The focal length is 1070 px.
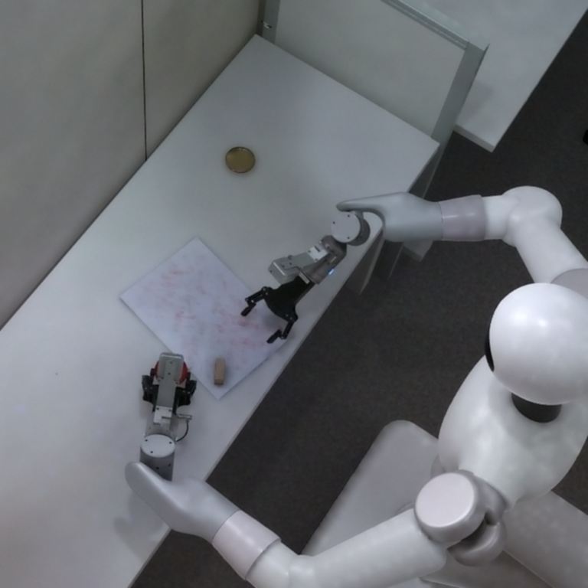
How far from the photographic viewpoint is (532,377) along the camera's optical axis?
1.488m

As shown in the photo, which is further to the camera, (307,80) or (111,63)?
(307,80)

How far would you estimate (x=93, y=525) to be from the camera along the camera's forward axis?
1980 millimetres

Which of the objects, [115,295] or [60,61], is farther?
[115,295]

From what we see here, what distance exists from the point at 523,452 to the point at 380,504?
0.924m

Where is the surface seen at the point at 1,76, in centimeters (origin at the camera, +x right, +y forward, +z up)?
(-43.8, 160.6, 32.4)

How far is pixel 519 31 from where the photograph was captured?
2607mm

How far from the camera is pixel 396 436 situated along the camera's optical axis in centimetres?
262.1

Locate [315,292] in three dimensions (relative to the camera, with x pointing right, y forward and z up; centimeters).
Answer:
(4.4, 223.8, 0.2)

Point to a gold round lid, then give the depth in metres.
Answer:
(241,164), 2.353 metres

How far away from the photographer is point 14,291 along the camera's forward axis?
2107 mm

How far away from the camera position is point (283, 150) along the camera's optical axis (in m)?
2.382

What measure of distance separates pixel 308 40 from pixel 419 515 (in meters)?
1.213

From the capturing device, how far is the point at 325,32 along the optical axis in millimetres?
2364

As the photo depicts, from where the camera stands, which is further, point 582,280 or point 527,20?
point 527,20

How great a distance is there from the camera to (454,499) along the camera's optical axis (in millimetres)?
1626

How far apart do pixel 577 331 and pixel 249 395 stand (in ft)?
2.727

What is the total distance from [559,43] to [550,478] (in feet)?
4.264
